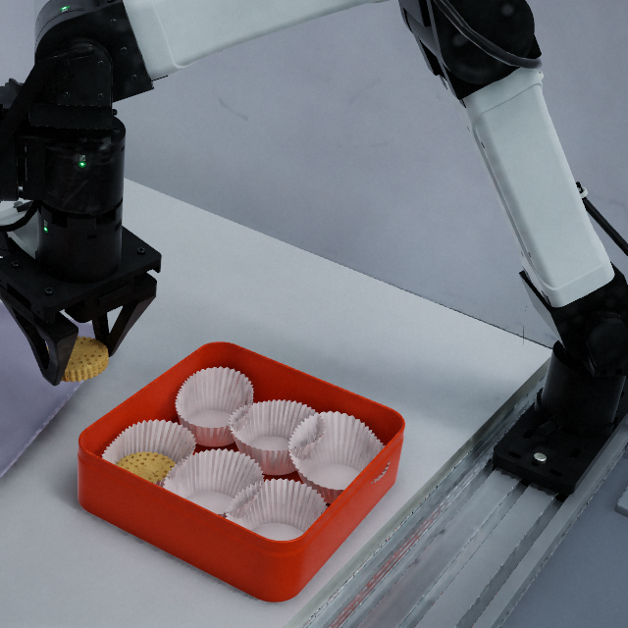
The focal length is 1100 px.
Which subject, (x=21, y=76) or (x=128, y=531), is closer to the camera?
(x=128, y=531)

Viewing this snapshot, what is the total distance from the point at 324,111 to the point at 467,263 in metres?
0.22

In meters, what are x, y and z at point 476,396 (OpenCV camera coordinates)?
(0.145, 0.074, 0.988)

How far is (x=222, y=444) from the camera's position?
880 millimetres

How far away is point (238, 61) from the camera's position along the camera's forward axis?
3.975ft

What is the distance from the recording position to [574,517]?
86.7 cm

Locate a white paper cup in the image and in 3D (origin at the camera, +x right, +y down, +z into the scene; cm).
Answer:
(171, 436), at (-11.0, 9.4, 85.0)

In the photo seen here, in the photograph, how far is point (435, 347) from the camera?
105.4cm

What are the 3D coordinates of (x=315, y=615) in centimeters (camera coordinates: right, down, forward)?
(0.1, 20.9, 76.3)

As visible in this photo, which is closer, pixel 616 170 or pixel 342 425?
pixel 342 425

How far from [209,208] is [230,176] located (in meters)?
0.06

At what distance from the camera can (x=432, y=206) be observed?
1.15 meters

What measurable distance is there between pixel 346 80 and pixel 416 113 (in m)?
0.09

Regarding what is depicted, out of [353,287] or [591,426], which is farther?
[353,287]

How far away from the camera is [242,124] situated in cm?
124.2

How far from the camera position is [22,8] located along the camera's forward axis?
4.377ft

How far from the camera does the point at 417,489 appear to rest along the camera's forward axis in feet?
2.84

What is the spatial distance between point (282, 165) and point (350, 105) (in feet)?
0.40
